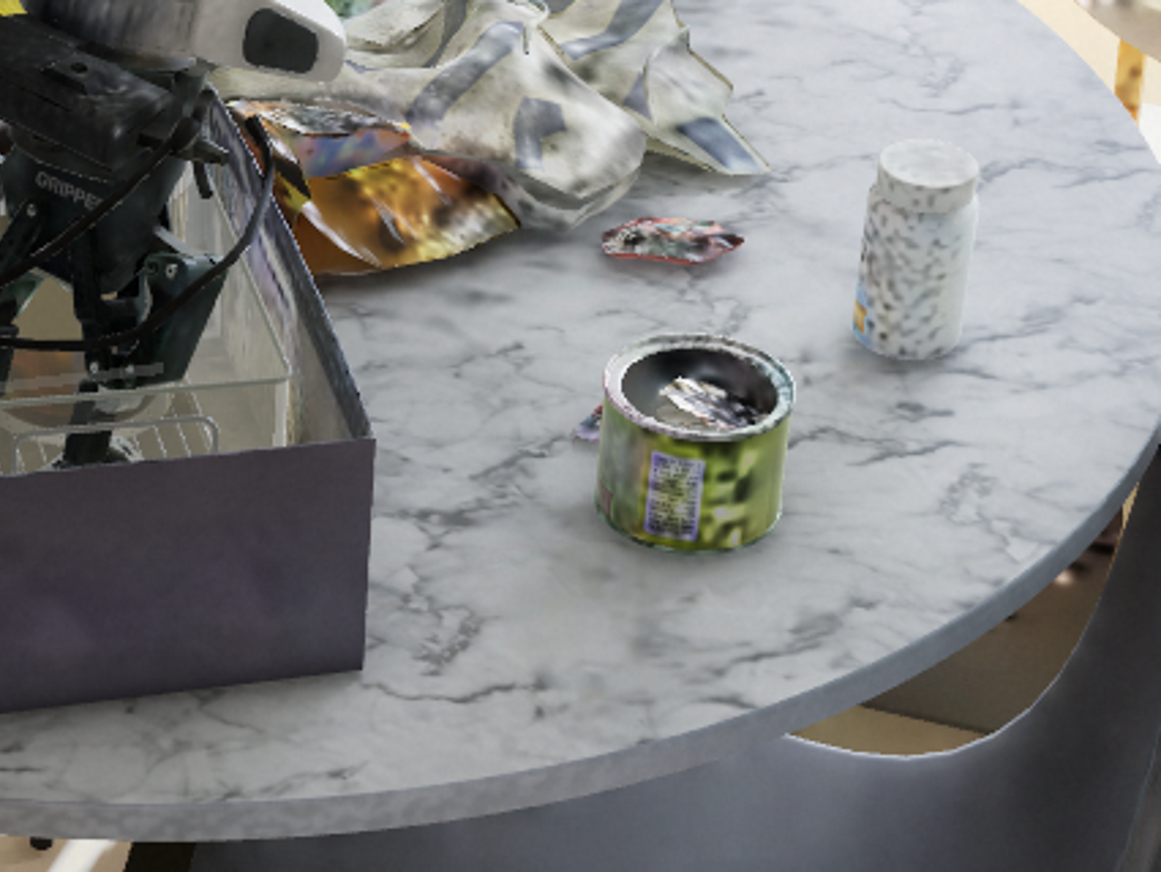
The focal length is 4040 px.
Input: What's the short cylindrical container at [660, 472]'s width, in centimetres? Return JSON.
Output: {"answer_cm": 8}
Input: From where this photo was taken, how far away is the small wrapper, in centimetres? Return JSON.
Output: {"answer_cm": 198}
Input: Based on this photo, what's the distance between the short cylindrical container at [660, 472] and the white speckled bottle at [930, 312], in centimetres? Return JSON.
Output: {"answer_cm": 21}
Input: I want to know how far the short cylindrical container at [660, 472] is from the camera. I need it in centimetres. Return JSON.
Output: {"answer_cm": 175}
